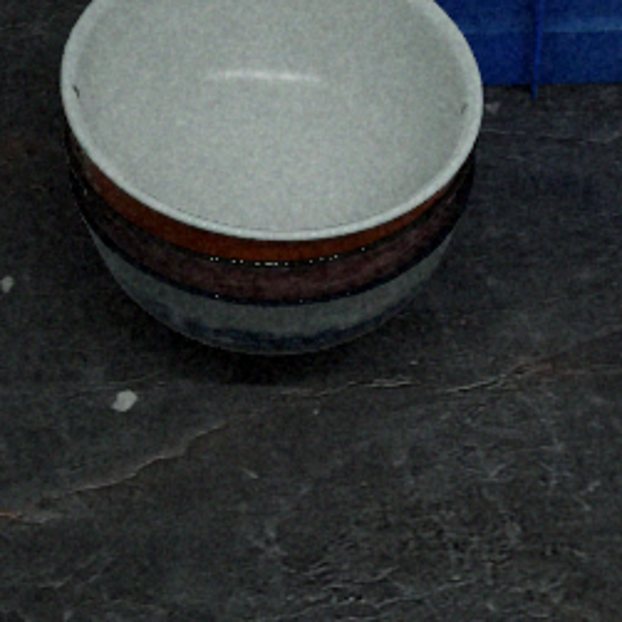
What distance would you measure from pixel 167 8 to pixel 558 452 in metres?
0.171

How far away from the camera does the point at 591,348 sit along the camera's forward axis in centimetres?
100.3

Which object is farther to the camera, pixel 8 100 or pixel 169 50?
pixel 8 100

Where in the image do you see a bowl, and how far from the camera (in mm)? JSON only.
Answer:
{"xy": [234, 120], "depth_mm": 1000}

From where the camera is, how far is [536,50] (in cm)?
105.7

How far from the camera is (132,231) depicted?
0.932m

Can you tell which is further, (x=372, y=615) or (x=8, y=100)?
(x=8, y=100)

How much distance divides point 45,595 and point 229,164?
0.139 m

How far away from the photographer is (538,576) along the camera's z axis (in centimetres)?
94.4

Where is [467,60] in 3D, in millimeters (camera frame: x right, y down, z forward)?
(44, -71, 965)

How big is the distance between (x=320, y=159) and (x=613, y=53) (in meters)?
0.125

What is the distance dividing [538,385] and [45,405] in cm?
14.3

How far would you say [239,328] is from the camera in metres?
0.947

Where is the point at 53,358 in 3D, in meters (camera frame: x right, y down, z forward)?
(-0.075, 0.014, 1.001)

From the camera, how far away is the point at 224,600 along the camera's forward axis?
0.938 m

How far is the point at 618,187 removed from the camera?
41.35 inches

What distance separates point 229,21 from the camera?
3.284ft
